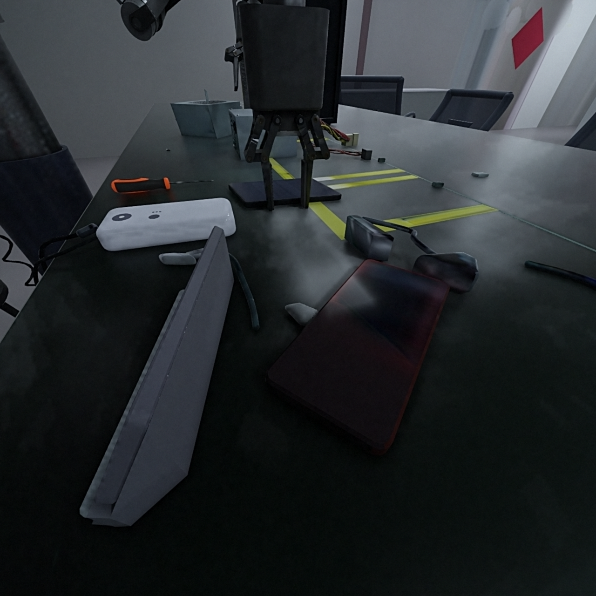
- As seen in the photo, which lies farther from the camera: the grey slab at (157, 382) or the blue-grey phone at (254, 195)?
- The blue-grey phone.
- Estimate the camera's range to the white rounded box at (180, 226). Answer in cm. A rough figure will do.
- About 29 centimetres.
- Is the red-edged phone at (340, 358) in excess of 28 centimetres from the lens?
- No.
